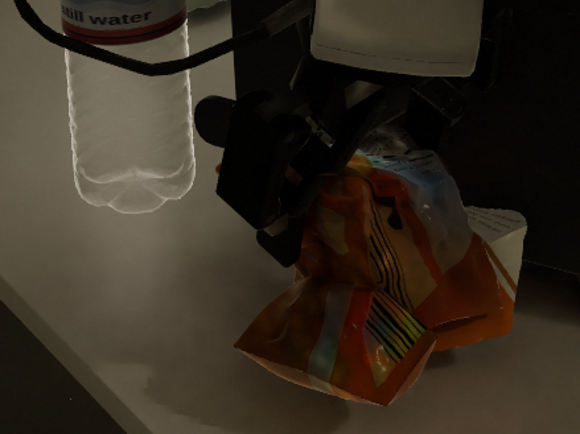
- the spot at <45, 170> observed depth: 4.9 ft
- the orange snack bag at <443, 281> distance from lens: 4.1 ft
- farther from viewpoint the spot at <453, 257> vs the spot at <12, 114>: The spot at <12, 114>
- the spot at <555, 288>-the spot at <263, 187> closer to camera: The spot at <263, 187>
